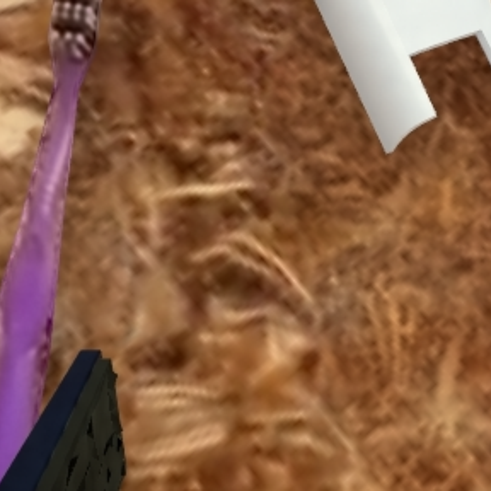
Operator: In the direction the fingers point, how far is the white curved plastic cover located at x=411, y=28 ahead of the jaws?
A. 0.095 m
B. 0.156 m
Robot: A
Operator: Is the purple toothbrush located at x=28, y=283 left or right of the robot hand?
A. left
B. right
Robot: A
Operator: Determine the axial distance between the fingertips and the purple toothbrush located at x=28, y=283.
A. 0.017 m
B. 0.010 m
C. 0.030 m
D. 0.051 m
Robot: D
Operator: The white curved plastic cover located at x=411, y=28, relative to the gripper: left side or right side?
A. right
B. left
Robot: A
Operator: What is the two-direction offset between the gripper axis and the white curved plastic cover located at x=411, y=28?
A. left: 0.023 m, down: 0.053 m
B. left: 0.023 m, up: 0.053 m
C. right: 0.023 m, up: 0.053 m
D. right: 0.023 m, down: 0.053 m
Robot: C
